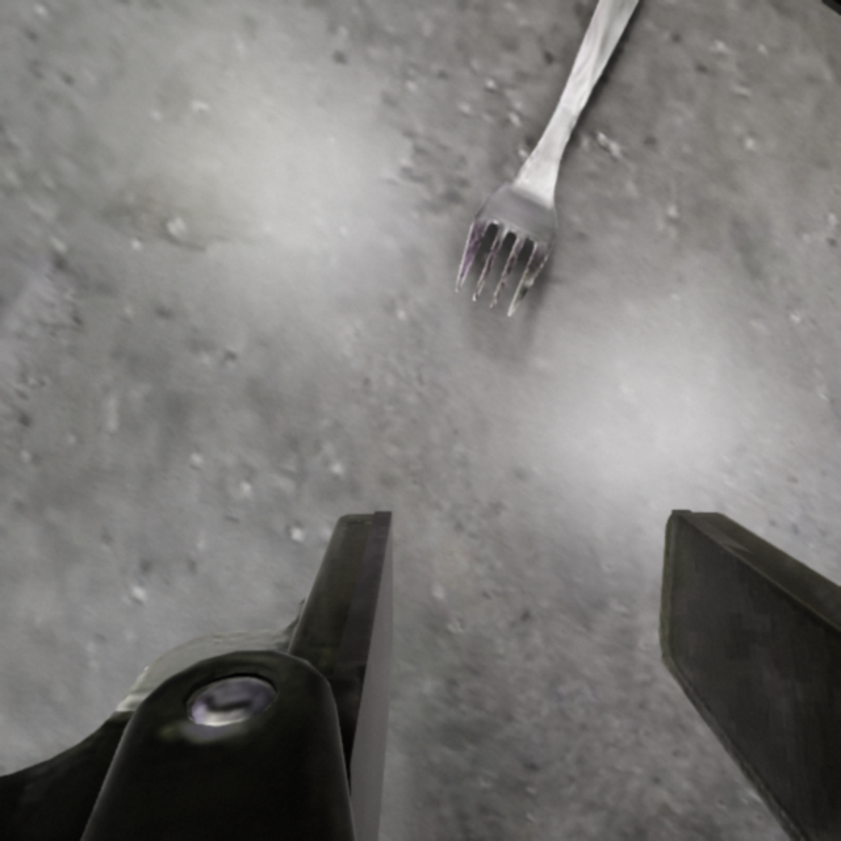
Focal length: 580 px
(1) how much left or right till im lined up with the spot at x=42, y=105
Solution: left: 0.129 m
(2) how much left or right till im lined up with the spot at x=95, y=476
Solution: left: 0.113 m
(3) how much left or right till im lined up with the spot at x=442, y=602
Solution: left: 0.008 m
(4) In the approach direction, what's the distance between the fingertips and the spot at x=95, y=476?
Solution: approximately 0.092 m
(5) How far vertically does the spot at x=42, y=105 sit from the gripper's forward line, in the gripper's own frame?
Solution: up: 0.101 m
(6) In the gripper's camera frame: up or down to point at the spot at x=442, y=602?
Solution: down
